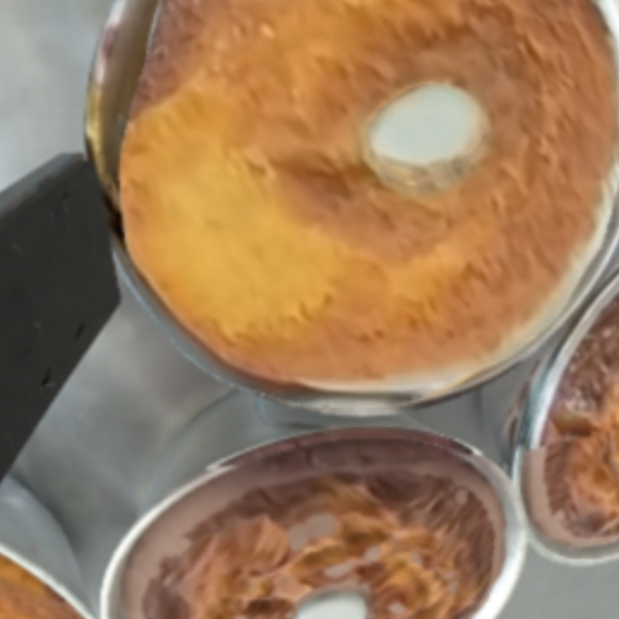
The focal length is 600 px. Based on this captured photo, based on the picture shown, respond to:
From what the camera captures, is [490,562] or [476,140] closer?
[476,140]

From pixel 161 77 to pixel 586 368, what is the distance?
196 millimetres

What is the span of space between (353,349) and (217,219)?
6.2 cm

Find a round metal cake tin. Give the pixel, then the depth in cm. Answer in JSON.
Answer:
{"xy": [130, 8], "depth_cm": 15.0}

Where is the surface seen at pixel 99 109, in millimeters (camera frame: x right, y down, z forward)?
(-60, -55, 157)

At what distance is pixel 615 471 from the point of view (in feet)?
0.837

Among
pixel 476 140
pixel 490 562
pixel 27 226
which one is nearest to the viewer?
pixel 27 226

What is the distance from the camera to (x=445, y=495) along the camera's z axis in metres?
0.236

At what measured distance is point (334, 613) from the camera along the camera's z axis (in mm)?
240

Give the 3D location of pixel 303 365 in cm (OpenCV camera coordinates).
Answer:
(-0.2, 1.8, 19.4)

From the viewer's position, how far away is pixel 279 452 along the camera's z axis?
0.713ft

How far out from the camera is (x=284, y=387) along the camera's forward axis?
0.195 metres

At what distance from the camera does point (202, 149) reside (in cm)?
16.2

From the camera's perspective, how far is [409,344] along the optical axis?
0.659 feet

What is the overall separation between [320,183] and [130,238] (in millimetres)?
58

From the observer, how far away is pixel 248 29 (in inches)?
6.12

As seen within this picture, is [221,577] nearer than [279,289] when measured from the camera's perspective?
No

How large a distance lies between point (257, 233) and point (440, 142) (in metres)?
0.063
